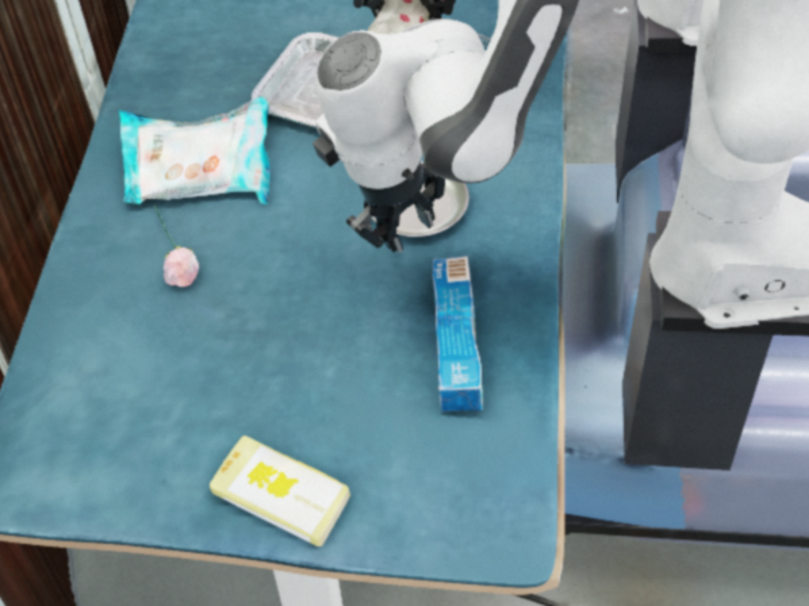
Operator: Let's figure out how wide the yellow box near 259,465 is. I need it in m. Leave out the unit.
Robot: 0.08
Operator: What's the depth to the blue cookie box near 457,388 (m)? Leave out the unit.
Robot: 1.44
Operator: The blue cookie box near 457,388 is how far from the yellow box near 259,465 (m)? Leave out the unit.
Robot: 0.24
